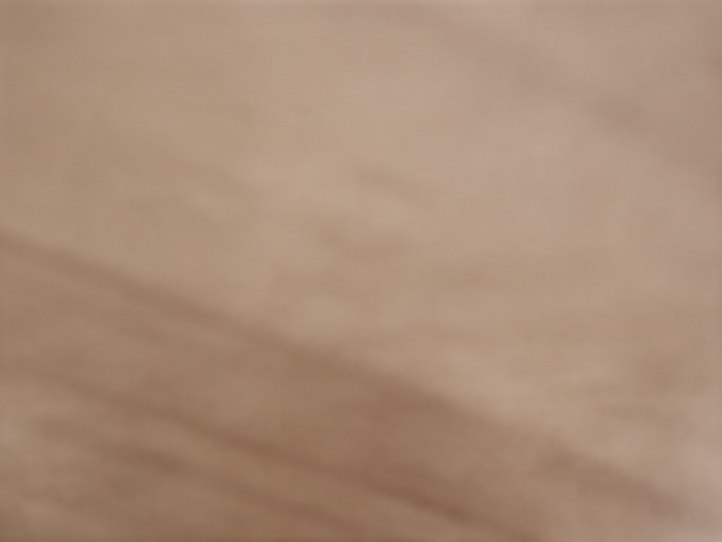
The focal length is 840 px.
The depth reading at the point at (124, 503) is 10.0 cm.
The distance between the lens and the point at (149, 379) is 9.0 cm.
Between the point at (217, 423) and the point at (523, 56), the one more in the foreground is the point at (523, 56).
